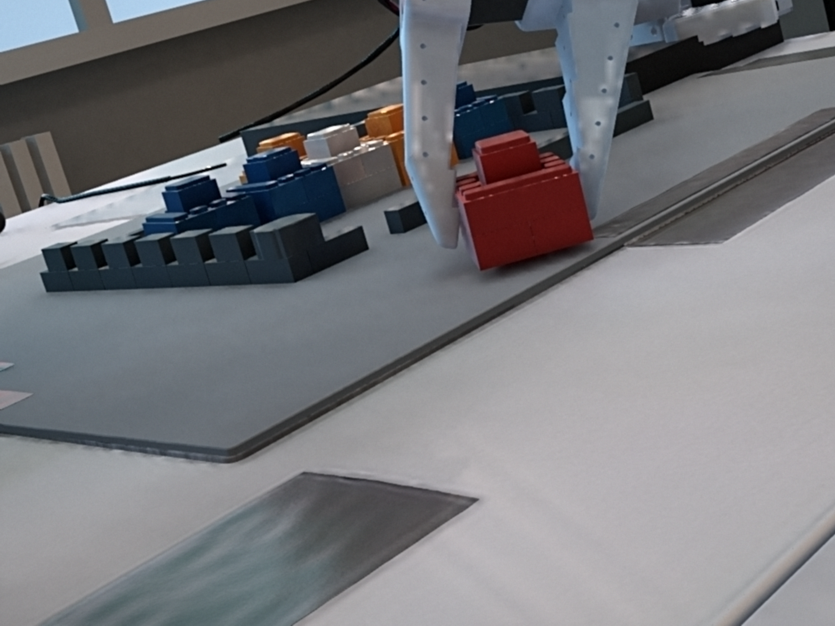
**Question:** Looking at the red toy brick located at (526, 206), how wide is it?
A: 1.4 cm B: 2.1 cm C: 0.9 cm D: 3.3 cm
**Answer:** D

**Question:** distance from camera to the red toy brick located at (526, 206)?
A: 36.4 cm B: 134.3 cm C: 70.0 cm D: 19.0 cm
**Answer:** A

